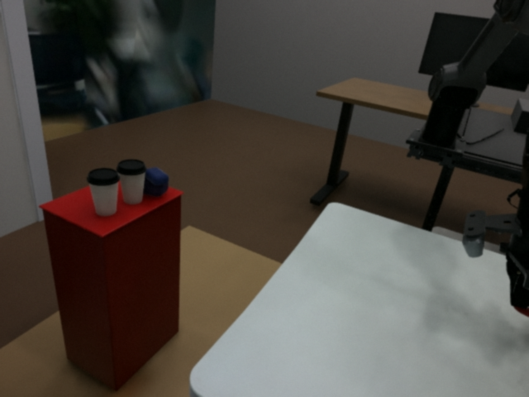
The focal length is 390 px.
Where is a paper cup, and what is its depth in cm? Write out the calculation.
Position in the image: (99, 187)
Edges: (103, 168), (103, 215)
Size in pixels = 215 - 168 = 47 px
True size ~ 13.2 cm
Depth = focal length * true size / size in pixels = 390 * 13.2 / 47 = 109.5 cm
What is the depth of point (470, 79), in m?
0.797
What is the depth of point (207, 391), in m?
0.465
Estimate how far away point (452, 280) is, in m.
0.720
